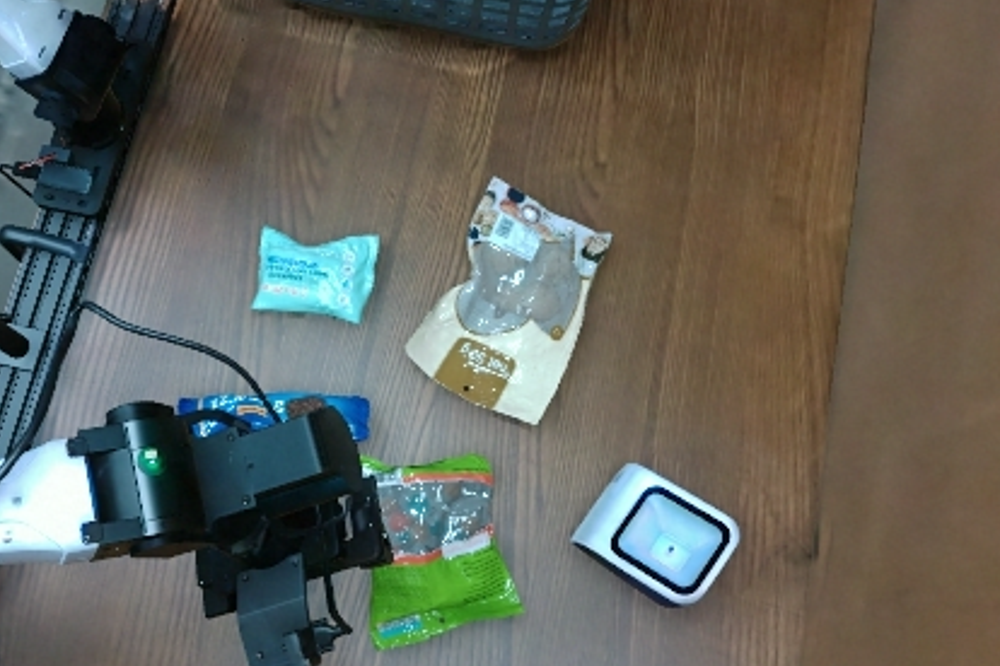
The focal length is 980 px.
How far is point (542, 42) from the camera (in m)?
1.004
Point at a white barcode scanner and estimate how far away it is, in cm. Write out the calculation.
Location: (653, 529)
Opposite edges: (599, 498), (717, 576)
Apparent span = √((717 - 599)² + (576 - 498)²) = 141 px
Actual span ≈ 12.2 cm
Depth = focal length × actual span / apparent span = 980 × 12.2 / 141 = 84.8 cm
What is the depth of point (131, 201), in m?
1.012
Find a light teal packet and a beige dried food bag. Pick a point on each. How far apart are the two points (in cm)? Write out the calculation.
Light teal packet: at (286, 273), depth ≈ 96.1 cm
Beige dried food bag: at (522, 339), depth ≈ 93.6 cm
Offset in the image plane ≈ 23.7 cm
Depth offset = 96.1 - 93.6 = 2.5 cm
Total distance = √(offset in the image plane² + depth offset²) = √(23.7² + 2.5²) = 23.8 cm
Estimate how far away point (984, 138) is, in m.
0.744
